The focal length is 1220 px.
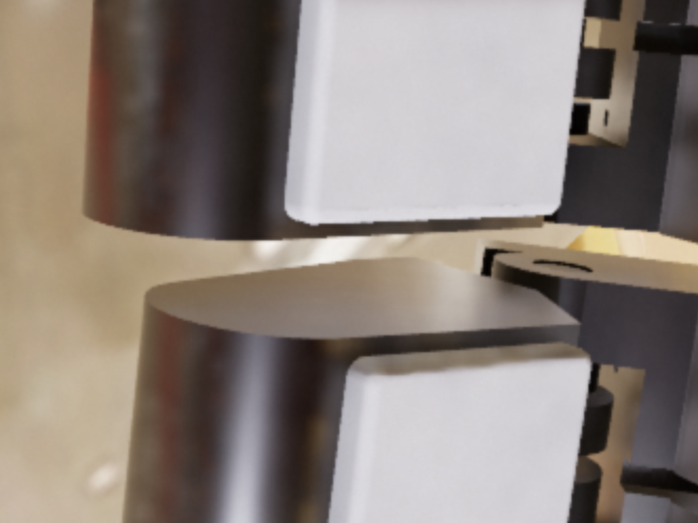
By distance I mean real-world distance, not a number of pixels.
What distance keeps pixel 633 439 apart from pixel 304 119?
0.04 meters

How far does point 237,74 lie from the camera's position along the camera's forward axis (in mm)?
70

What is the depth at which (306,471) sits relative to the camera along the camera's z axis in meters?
0.07

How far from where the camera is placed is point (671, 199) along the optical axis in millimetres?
99

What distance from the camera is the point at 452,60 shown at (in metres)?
0.08

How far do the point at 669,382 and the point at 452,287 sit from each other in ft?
0.06

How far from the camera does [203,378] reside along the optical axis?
0.07 meters

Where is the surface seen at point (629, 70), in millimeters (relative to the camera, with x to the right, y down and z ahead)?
(23, -16, 101)

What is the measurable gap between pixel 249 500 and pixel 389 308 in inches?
0.68

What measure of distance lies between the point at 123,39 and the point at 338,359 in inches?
0.90

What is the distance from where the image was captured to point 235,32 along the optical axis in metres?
0.07

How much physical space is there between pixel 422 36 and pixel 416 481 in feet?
0.09

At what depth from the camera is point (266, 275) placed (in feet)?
0.29

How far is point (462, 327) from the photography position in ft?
0.26

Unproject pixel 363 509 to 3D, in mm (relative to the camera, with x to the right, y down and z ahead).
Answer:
(1, 15, 73)

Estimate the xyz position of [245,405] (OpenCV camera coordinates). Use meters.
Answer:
(-0.006, 0.008, 0.072)

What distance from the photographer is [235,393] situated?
0.234 ft
